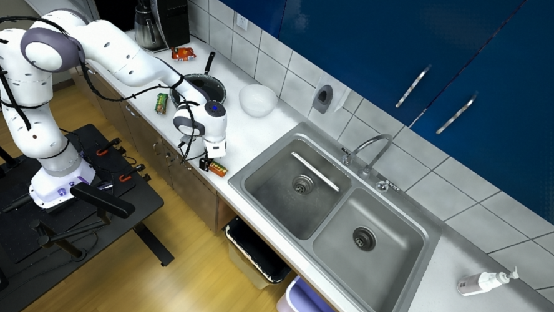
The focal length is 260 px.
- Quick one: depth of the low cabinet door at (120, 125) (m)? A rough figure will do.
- 1.8 m
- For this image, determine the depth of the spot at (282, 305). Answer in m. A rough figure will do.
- 1.5 m
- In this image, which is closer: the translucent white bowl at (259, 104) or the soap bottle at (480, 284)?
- the soap bottle
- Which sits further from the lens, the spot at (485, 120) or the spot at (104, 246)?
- the spot at (104, 246)
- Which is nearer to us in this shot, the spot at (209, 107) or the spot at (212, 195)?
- the spot at (209, 107)
